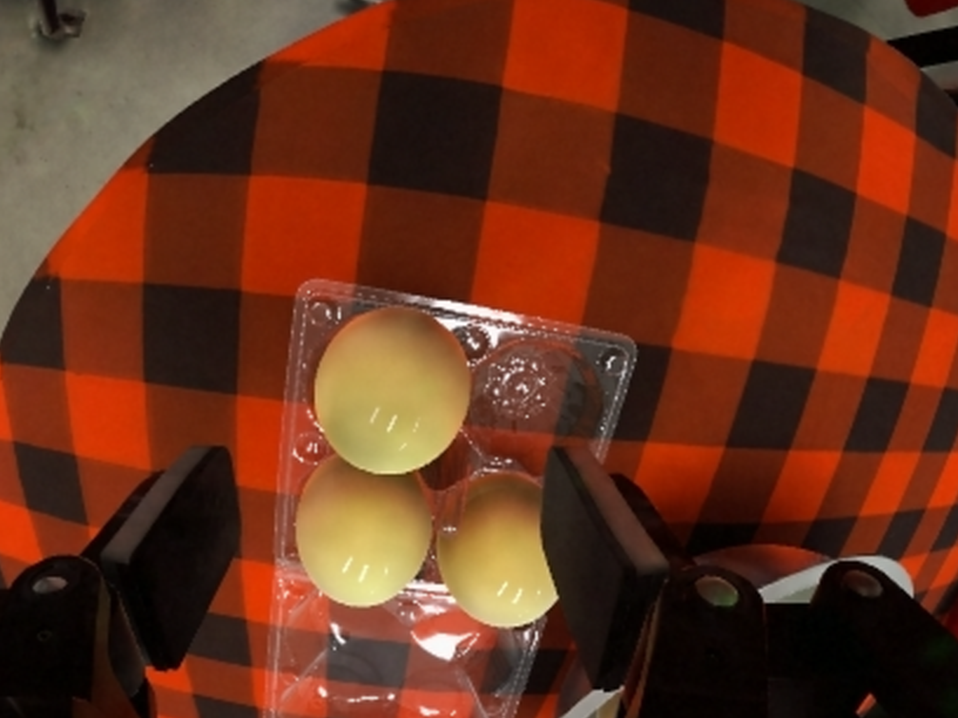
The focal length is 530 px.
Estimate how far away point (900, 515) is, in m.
0.218
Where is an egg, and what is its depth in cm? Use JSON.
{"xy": [414, 416], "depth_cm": 12.2}
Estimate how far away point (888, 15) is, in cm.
74.2
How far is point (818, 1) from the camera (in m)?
0.752
